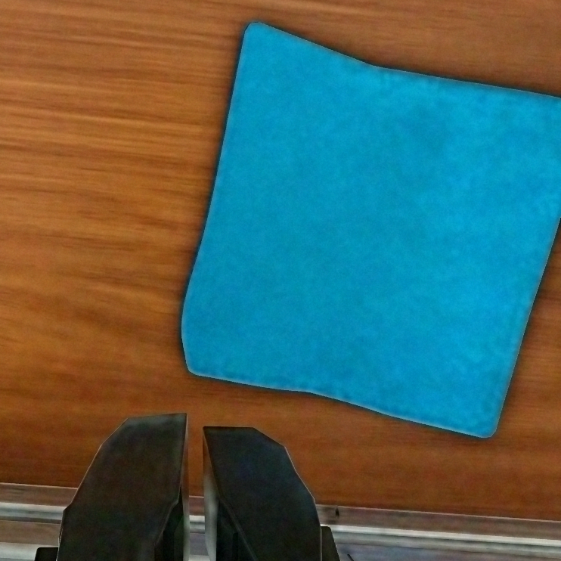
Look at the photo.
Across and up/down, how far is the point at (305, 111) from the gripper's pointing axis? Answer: Right 34 millimetres and up 51 millimetres
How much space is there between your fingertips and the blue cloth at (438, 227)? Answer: About 138 millimetres
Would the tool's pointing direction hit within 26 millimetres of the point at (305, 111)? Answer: No
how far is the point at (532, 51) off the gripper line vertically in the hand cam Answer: Up 68 millimetres
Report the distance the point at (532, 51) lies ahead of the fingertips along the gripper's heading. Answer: About 122 millimetres
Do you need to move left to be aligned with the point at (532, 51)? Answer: No
